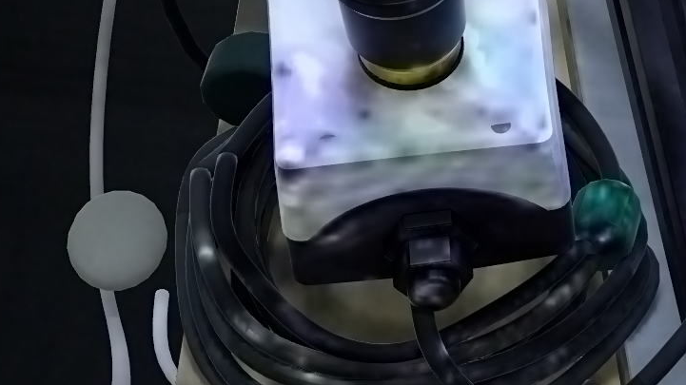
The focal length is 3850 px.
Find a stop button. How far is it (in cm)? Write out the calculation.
Pixel: (374, 64)
Edges: (273, 123), (556, 88)
Size in the image = √((556 − 273)² + (123 − 88)²) = 285 px
Real size ≈ 7.8 cm
Distance = focal length × real size / size in the image = 3850 × 7.8 / 285 = 105.4 cm
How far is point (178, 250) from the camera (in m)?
1.109
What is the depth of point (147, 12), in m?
2.425
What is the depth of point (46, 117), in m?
2.353
